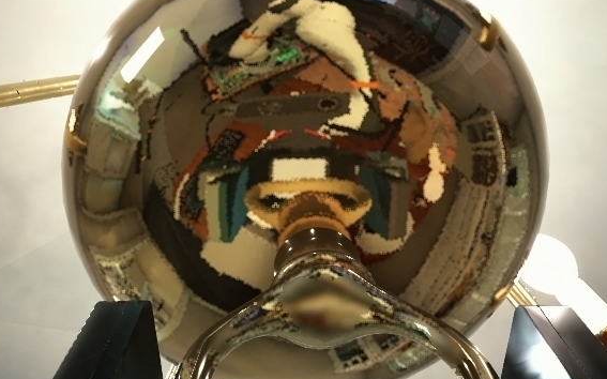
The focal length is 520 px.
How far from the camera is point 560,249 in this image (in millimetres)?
401

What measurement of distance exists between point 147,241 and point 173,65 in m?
0.03

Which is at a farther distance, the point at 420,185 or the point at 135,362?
the point at 420,185

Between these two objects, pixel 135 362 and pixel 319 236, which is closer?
pixel 135 362

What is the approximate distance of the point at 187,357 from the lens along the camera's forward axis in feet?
0.22

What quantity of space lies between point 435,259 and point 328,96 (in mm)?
39

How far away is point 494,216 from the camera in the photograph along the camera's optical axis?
0.340 ft

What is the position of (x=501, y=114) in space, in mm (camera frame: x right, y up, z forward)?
(38, 14, 100)

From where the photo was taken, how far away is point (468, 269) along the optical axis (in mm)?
106

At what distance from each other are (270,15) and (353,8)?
0.048 ft

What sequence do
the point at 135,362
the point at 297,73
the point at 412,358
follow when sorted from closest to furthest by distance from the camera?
the point at 135,362
the point at 297,73
the point at 412,358

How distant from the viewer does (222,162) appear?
0.09m

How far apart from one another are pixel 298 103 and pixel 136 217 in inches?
1.51

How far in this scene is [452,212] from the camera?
10.0cm

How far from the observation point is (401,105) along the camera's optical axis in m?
0.09

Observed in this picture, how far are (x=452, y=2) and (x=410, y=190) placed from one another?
3.7 cm

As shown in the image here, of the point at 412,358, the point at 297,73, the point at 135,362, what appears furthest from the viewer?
the point at 412,358

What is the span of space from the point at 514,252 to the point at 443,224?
0.073ft

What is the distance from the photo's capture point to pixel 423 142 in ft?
0.31

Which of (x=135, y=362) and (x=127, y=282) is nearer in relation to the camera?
(x=135, y=362)

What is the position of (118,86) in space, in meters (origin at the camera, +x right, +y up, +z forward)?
(-0.035, 0.019, 0.097)

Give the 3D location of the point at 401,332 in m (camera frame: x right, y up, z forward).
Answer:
(0.015, -0.021, 0.077)

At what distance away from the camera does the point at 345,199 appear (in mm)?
96
